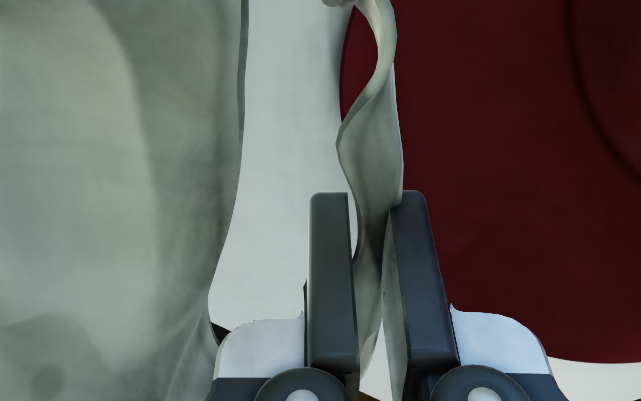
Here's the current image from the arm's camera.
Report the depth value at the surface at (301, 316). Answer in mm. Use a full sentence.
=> The camera sees the surface at (301, 316) at a depth of 80mm.
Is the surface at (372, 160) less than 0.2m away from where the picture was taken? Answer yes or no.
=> yes
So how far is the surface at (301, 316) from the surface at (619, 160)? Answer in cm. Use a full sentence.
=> As the crow flies, the surface at (301, 316) to the surface at (619, 160) is 12.2cm.
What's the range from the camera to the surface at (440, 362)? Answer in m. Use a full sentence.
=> The estimated depth of the surface at (440, 362) from the camera is 0.071m.
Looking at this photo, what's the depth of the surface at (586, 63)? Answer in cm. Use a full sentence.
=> From the lens, the surface at (586, 63) is about 14.5cm away.
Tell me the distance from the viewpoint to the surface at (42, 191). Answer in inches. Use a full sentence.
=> The estimated depth of the surface at (42, 191) from the camera is 3.1in.
